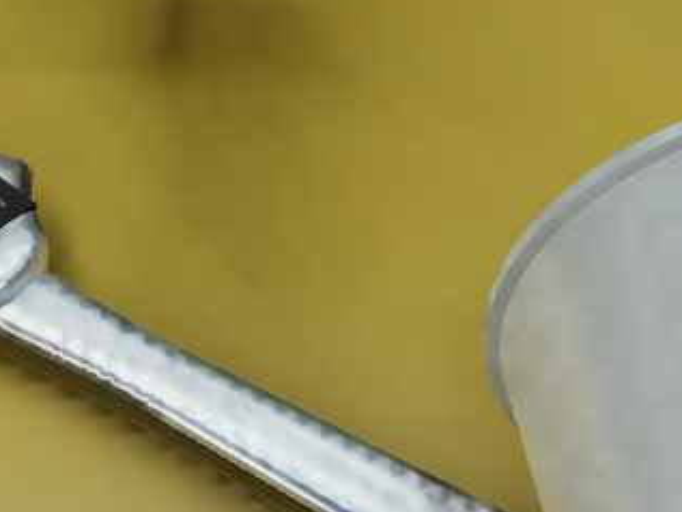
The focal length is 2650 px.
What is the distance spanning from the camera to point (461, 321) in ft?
1.29

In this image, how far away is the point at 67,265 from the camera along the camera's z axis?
395 mm

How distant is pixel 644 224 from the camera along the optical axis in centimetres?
31.0

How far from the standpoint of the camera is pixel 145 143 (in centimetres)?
41.7

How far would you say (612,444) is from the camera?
304mm

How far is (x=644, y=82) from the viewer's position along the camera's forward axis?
17.30 inches

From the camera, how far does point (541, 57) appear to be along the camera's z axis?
1.449 feet

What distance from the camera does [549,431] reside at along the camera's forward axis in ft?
1.04

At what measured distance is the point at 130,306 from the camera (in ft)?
1.28
